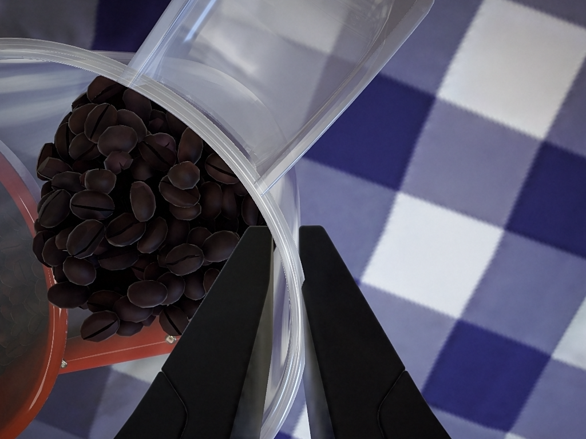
ok so the spot at pixel column 527, row 200 and the dark beans at column 165, row 216, which one is further away from the camera in this shot
the spot at pixel column 527, row 200

Figure out whether the spot at pixel column 105, row 267 or the spot at pixel column 218, row 354 is nearer the camera.
the spot at pixel column 218, row 354

For this image, determine the depth of the spot at pixel column 459, row 202.
25.9cm

Say the depth of the spot at pixel column 132, row 285.
15.6cm

Tell me the distance from the viewpoint to the spot at pixel column 189, row 266.
15.5cm

So how far away from us is the spot at pixel column 506, row 26 in this picture?
23.7cm

